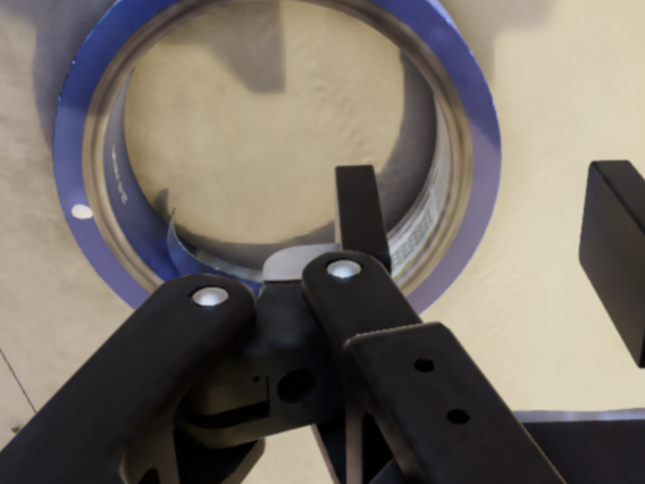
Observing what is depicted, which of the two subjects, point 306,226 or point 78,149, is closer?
point 78,149

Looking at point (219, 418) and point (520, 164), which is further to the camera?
point (520, 164)

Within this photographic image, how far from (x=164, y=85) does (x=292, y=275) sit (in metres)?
0.092

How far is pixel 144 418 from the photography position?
96 millimetres

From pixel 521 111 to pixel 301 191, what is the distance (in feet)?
0.184

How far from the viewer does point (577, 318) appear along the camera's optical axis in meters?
0.238

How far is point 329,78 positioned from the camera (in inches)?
8.15

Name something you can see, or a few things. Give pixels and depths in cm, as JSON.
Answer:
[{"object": "blue tape roll", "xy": [425, 245], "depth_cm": 20.0}]

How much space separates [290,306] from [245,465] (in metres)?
0.023

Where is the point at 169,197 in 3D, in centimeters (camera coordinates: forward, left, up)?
(22.0, 3.8, 1.1)

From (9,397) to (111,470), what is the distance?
0.175 m

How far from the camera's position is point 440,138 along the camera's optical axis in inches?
8.15

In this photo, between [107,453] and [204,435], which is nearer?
[107,453]

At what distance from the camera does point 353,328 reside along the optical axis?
0.356 feet

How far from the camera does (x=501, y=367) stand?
245 millimetres

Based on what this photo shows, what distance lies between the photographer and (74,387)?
0.326 ft

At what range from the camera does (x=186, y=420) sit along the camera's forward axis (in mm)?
121

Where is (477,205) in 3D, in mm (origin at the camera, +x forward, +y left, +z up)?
(194, -34, 8)
